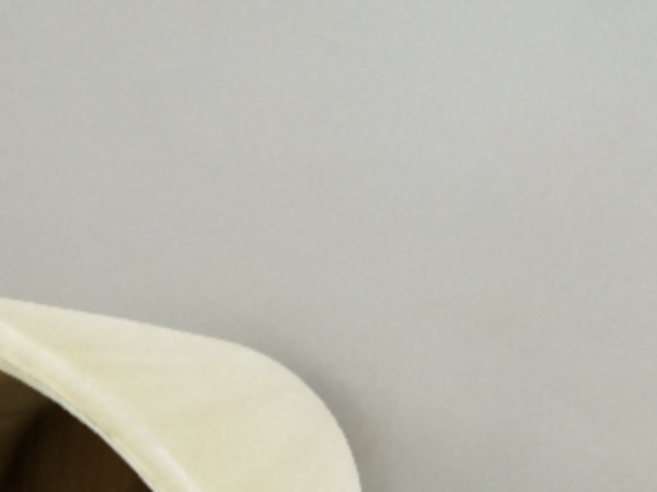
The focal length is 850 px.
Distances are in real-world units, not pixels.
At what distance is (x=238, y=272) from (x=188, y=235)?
0.01 metres

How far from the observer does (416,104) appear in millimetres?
201

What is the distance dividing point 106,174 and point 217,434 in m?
0.14

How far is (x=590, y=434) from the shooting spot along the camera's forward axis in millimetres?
187

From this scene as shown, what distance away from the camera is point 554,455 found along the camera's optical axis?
187 millimetres

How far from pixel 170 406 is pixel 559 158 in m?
0.14

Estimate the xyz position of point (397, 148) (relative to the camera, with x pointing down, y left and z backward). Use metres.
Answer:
(-0.022, -0.016, -0.199)

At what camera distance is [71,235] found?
0.661 feet

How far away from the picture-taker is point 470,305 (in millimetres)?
193

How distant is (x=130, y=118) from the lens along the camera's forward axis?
205 mm

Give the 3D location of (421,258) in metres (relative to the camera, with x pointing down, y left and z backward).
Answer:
(0.003, -0.022, -0.195)

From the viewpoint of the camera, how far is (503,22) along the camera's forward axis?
202 mm

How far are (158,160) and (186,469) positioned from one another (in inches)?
5.84

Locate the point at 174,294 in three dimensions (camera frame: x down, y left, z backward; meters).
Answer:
(0.012, 0.035, -0.198)

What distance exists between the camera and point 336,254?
197 millimetres

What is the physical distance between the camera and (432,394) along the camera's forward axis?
191mm

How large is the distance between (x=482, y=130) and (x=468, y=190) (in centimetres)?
1.4
